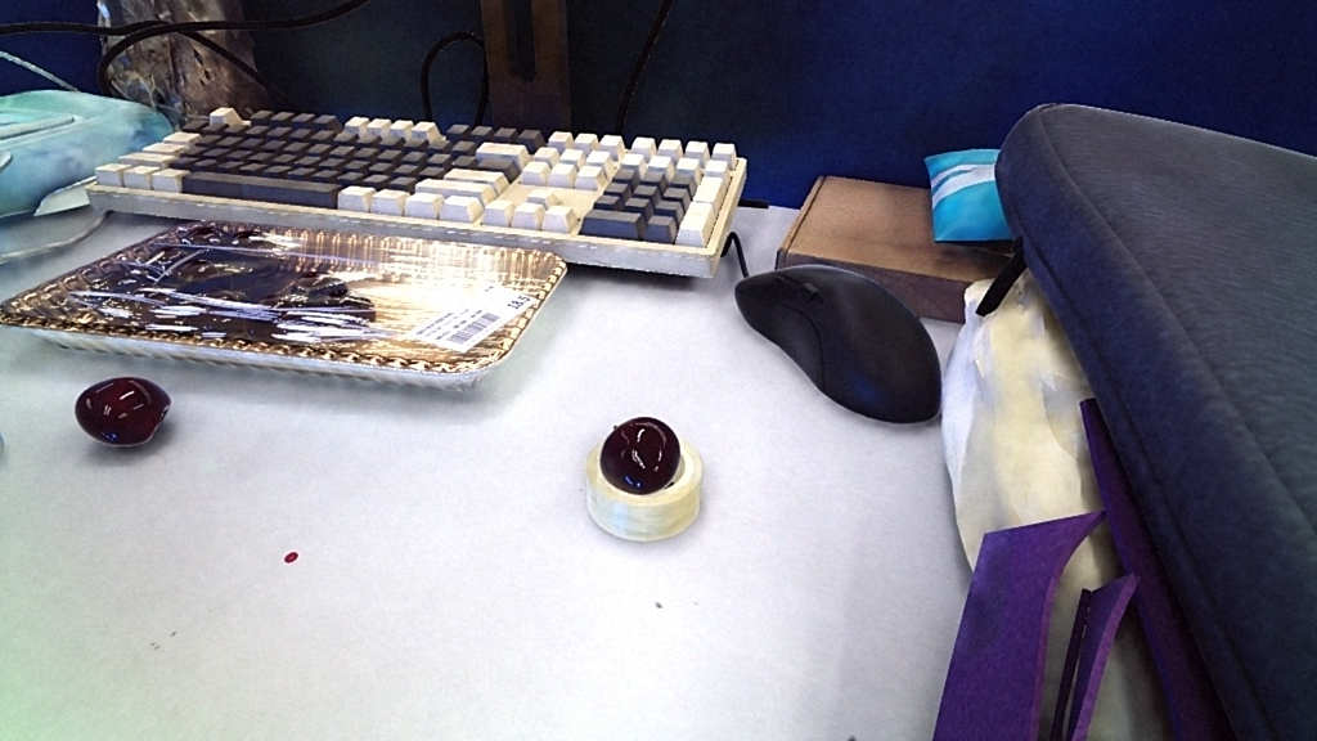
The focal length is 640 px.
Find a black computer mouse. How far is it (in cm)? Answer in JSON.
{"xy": [881, 359], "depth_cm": 27.0}
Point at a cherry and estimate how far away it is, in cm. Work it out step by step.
Pixel: (111, 405)
Edges: (123, 377), (123, 446)
Size in the image = 446 − 377 = 69 px
Actual size ≈ 2.6 cm
Depth = focal length × actual size / size in the image = 640 × 2.6 / 69 = 24.1 cm
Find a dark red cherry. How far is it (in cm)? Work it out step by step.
Pixel: (633, 462)
Edges: (599, 456), (681, 456)
Size in the image = 681 − 599 = 82 px
Actual size ≈ 2.8 cm
Depth = focal length × actual size / size in the image = 640 × 2.8 / 82 = 21.9 cm
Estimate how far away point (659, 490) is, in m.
0.211
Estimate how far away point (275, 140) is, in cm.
47.3
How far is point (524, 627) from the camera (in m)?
0.188
